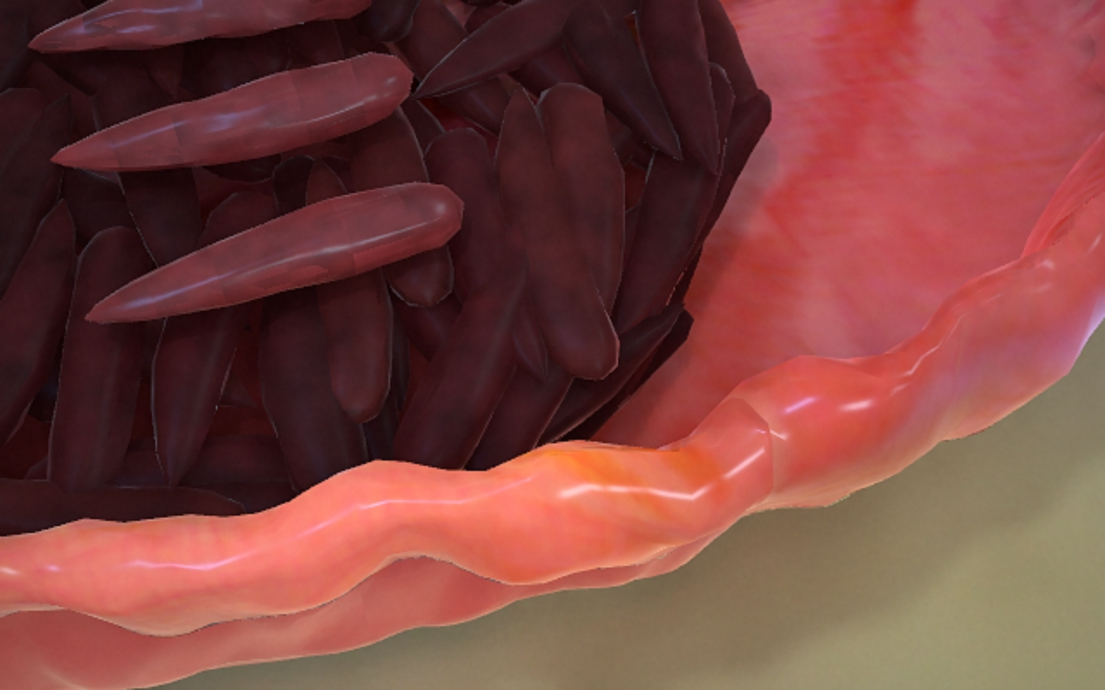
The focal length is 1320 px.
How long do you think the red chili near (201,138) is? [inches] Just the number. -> 1.9
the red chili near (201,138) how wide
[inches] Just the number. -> 0.4
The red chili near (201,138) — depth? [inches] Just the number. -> 7.2
